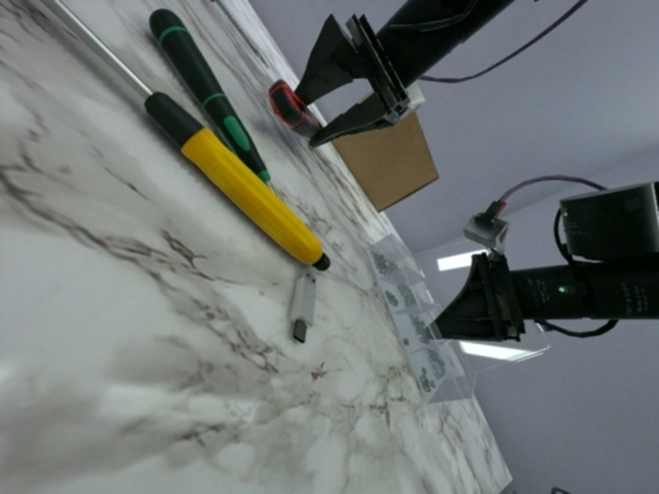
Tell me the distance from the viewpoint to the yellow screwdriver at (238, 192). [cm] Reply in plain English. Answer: Roughly 11.0 centimeters from the viewpoint.
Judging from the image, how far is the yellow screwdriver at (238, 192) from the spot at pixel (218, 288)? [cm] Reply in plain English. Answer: roughly 4.9 centimeters
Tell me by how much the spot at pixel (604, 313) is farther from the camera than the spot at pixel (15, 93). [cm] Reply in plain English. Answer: by 14.6 centimeters
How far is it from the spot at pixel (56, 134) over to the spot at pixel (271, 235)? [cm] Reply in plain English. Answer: Looks like 8.3 centimeters.
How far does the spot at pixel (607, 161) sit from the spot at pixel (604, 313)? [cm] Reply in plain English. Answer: That's roughly 93.5 centimeters.
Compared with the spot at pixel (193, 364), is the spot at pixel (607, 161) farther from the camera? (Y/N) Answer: Y.
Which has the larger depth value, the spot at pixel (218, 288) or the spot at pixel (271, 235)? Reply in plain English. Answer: The spot at pixel (271, 235) is further.
